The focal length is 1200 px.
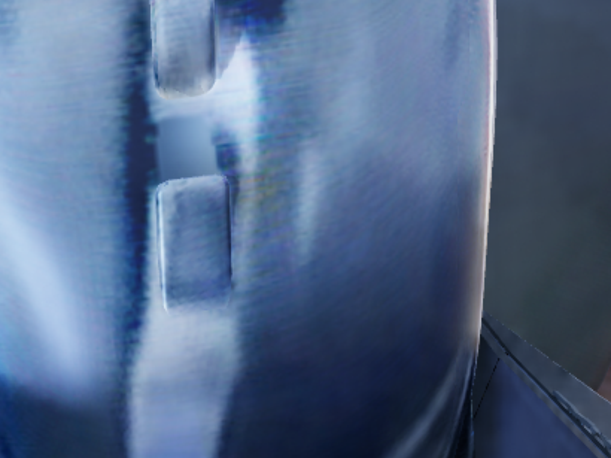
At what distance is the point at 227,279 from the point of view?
115 millimetres

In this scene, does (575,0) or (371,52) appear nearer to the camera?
(371,52)

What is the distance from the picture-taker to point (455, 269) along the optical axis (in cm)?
12.2

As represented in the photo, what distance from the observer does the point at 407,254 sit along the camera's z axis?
119mm

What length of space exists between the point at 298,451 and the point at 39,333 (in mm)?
28

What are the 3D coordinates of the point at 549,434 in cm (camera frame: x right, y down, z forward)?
(2.3, 1.9, 11.4)

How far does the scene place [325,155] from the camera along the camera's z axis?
11.7cm

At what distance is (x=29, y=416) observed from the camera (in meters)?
0.117

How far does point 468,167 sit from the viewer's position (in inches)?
4.86

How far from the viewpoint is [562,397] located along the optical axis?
0.376 ft

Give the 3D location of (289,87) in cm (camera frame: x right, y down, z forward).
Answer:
(-0.2, -1.4, 11.8)

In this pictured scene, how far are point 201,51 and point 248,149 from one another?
1.1 centimetres

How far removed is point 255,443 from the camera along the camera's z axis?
11.6 cm

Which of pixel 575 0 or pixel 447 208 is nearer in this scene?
pixel 447 208

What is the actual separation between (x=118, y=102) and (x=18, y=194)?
0.044 ft

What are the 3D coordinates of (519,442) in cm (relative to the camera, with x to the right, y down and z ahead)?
(2.1, 2.1, 12.3)

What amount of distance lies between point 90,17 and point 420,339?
46mm

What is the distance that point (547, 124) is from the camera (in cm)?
22.6

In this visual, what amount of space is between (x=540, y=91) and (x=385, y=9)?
112mm
